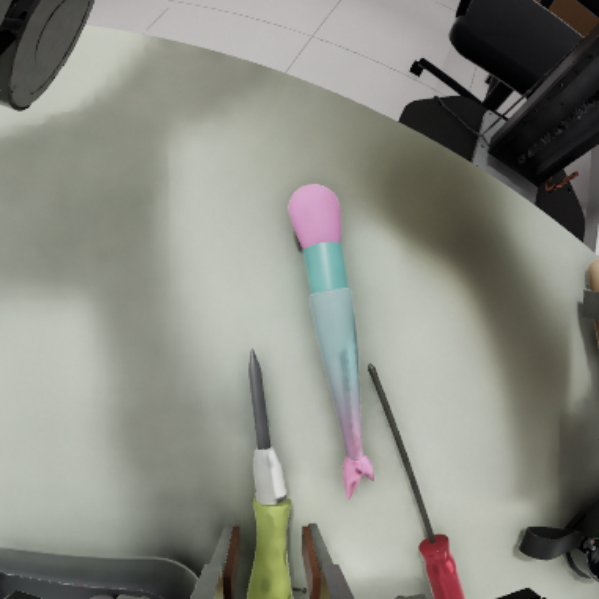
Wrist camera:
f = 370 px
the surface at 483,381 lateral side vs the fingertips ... right
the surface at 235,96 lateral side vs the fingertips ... left
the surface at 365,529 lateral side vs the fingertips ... right
